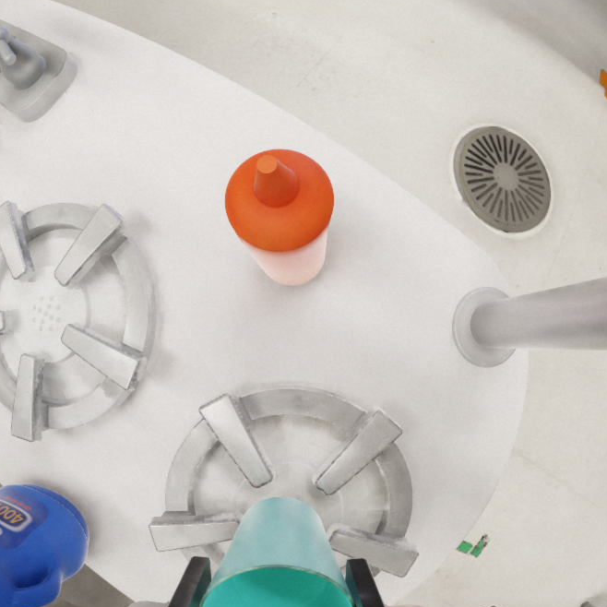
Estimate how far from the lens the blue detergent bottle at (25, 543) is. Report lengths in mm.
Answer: about 135 mm
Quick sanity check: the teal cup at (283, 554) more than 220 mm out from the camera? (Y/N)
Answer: N
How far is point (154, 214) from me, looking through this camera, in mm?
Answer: about 207 mm
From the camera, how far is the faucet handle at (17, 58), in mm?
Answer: about 173 mm
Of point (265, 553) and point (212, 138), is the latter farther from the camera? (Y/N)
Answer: Y
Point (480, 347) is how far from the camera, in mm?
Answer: about 201 mm
